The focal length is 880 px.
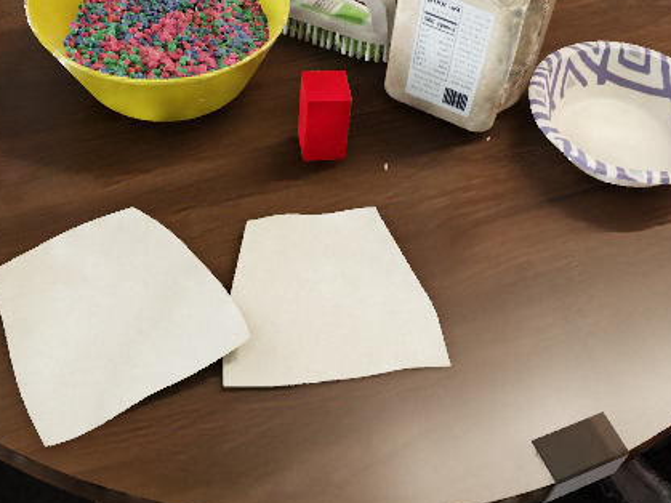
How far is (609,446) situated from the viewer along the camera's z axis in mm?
495

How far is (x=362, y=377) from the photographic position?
51.3 cm

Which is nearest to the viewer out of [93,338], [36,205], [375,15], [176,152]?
[93,338]

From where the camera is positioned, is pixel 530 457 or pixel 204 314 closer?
pixel 530 457

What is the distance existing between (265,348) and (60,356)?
4.49 inches

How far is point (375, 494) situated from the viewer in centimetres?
47.1

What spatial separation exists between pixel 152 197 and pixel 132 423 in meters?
0.161

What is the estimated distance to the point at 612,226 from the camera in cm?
59.8

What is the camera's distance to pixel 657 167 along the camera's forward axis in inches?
25.00

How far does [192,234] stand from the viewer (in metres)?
0.567

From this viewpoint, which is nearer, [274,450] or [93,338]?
[274,450]

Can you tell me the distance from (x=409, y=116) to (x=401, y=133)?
0.066ft

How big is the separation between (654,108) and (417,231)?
23.2 cm

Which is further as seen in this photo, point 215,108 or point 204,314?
point 215,108

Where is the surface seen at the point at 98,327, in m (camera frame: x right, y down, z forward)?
(-0.137, 0.044, 0.519)

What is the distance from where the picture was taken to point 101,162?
0.598m

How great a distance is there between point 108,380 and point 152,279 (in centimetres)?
7.1

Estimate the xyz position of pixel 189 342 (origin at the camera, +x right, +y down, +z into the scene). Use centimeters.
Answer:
(-8.3, 5.1, 51.0)

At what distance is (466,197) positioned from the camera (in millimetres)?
604

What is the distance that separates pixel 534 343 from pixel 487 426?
0.066 m

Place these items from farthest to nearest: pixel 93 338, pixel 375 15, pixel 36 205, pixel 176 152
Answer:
pixel 375 15, pixel 176 152, pixel 36 205, pixel 93 338

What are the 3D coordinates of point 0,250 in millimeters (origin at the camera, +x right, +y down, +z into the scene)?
(-203, -1, 549)

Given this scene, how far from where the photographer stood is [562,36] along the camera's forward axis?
0.722 meters
